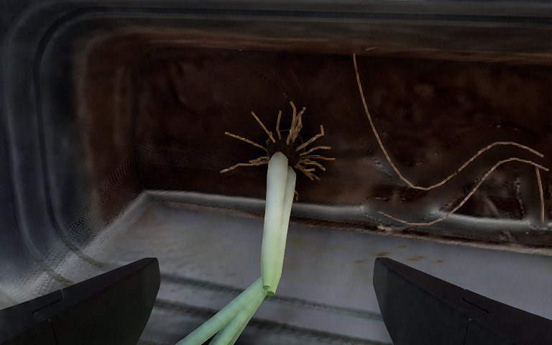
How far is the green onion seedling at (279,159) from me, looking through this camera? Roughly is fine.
The depth is 17 cm.
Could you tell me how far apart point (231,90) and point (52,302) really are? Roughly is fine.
~14 cm
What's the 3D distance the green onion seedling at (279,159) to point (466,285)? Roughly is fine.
Somewhere around 10 cm.
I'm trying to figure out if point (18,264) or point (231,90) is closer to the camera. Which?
point (18,264)
